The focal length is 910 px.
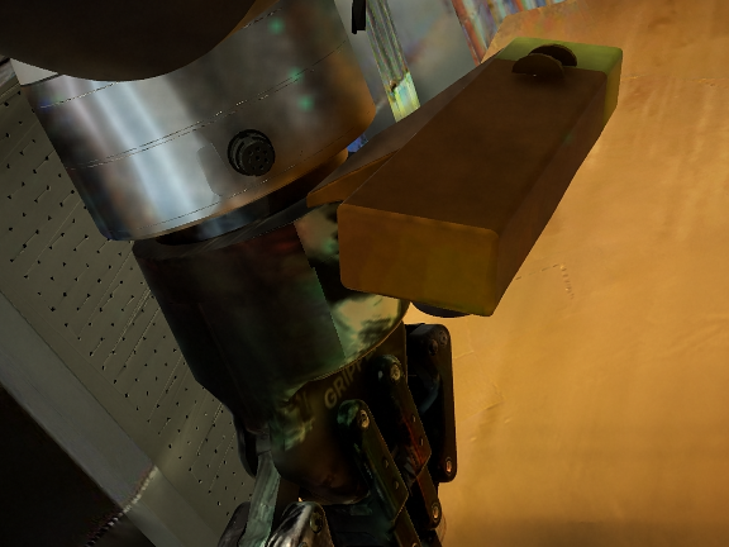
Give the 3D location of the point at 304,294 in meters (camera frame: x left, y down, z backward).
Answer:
(0.016, 0.006, -0.248)

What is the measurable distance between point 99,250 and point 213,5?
108.7cm

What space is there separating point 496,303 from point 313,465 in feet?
0.34

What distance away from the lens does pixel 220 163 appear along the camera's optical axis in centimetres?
22.8

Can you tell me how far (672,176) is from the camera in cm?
62.1

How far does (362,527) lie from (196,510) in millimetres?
1004

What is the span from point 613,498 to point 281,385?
0.25 meters

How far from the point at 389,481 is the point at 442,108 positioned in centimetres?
12.1

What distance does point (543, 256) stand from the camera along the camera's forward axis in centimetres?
61.7

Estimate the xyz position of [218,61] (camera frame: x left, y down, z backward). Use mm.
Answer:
(35, -51, -220)

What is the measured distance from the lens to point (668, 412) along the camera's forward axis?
0.47m

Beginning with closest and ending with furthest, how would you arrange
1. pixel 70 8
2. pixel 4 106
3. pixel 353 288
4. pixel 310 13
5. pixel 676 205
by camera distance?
pixel 70 8, pixel 353 288, pixel 310 13, pixel 676 205, pixel 4 106

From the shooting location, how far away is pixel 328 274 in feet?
0.82

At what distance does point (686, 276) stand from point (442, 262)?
0.40 metres

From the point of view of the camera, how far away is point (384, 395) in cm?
30.0

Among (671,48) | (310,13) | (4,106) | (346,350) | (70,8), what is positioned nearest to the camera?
(70,8)

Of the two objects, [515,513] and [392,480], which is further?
[515,513]

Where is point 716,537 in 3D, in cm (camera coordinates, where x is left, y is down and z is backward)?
(-15.9, 12.0, -40.5)

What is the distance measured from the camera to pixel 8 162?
41.56 inches

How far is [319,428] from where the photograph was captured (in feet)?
0.90

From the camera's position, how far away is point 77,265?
1.12 m

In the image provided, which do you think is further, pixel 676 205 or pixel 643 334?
pixel 676 205

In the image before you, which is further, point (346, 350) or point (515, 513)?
point (515, 513)
